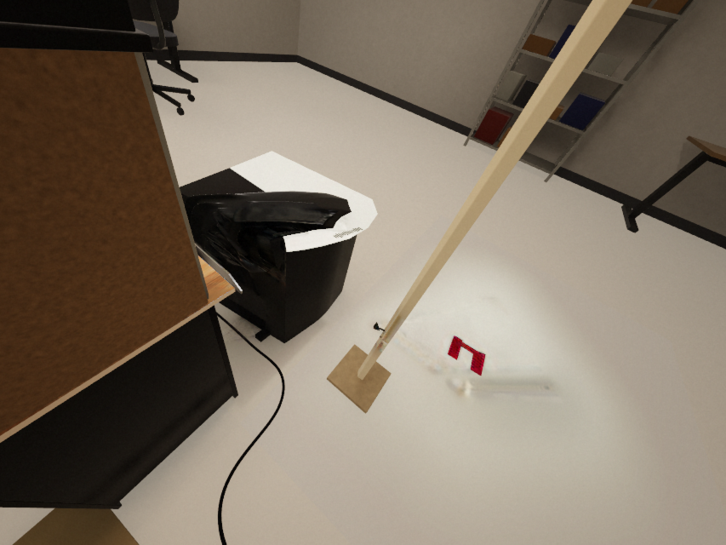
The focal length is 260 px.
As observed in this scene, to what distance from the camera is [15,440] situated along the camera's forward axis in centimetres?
27.4

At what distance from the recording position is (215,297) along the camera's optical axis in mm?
447

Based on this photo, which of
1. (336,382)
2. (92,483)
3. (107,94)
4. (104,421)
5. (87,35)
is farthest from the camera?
(336,382)

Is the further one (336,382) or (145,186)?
(336,382)

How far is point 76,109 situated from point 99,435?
19.81 inches

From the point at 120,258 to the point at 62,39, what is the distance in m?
0.196

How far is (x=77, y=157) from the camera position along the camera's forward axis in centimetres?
19.4

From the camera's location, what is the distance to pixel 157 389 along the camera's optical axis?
0.450 m

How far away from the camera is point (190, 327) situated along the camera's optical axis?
1.413 feet

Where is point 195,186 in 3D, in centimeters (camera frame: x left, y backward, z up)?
(51.3, -71.1, 25.2)

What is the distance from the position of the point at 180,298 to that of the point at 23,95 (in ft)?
0.920

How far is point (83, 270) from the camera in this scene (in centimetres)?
24.1

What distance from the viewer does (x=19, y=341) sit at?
0.736 ft

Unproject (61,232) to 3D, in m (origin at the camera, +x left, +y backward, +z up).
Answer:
(0.284, -0.210, 0.037)

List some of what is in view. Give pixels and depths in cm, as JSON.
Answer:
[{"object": "black jacket", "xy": [226, 232], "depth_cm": 65.3}]

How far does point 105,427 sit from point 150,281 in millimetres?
298

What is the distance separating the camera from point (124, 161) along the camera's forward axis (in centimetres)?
22.3

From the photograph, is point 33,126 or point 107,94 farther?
point 107,94
